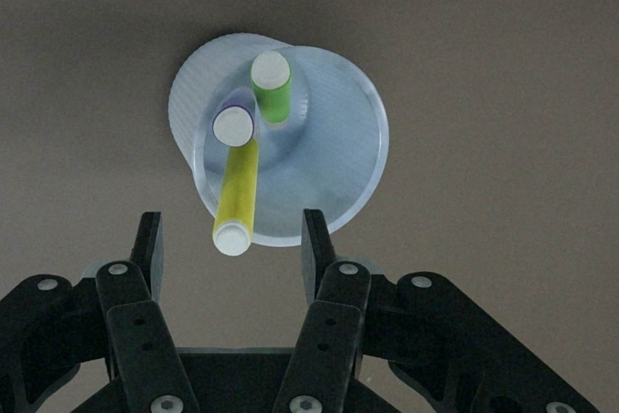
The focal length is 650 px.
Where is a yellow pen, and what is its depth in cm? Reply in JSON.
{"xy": [229, 209], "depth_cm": 26.0}
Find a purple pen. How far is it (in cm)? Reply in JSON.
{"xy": [229, 130], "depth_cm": 23.5}
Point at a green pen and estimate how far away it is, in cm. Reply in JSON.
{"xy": [266, 66], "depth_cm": 24.0}
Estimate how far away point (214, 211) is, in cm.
28.8
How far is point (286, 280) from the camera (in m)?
0.42
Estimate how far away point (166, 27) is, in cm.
35.2
